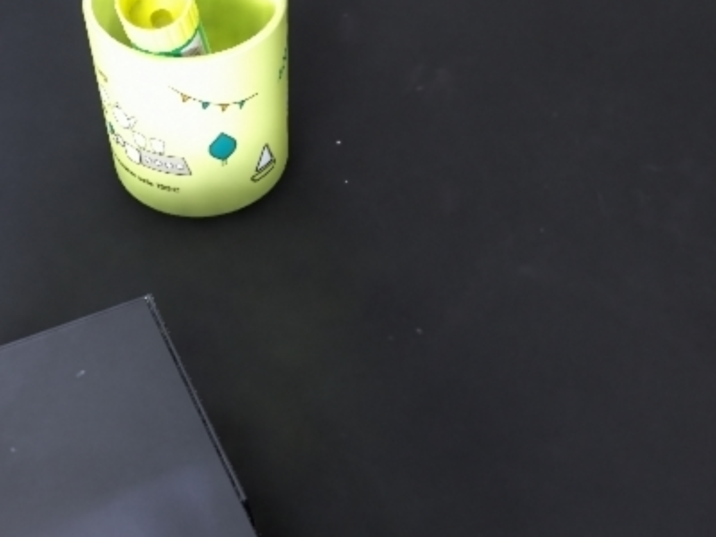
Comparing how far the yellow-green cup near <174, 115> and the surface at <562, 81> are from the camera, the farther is the surface at <562, 81>.
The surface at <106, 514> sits 0.36 meters from the camera.
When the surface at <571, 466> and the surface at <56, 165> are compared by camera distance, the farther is the surface at <56, 165>.
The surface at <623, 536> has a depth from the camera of 0.44 meters.
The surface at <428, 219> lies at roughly 0.54 meters from the camera.
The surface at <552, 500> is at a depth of 0.45 meters.
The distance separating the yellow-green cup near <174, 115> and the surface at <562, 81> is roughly 0.23 meters.
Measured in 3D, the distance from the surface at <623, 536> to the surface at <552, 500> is 0.03 meters.
